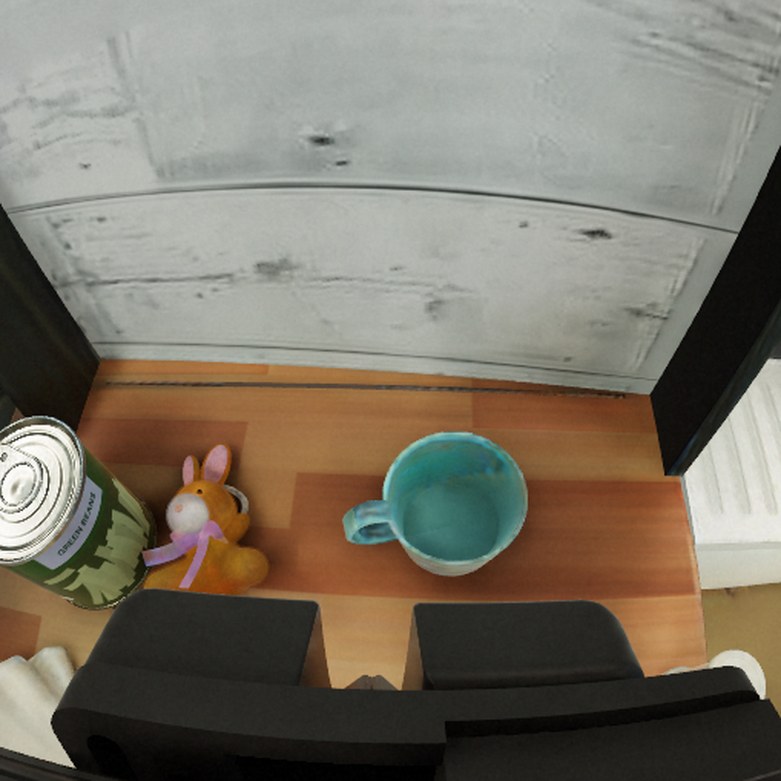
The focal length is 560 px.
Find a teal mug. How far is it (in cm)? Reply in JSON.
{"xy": [470, 488], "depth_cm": 26.2}
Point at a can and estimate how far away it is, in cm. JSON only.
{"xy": [89, 543], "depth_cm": 20.2}
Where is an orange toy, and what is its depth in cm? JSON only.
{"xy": [198, 519], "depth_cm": 22.8}
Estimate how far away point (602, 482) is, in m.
0.265
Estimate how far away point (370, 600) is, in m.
0.242
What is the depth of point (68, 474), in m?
0.197
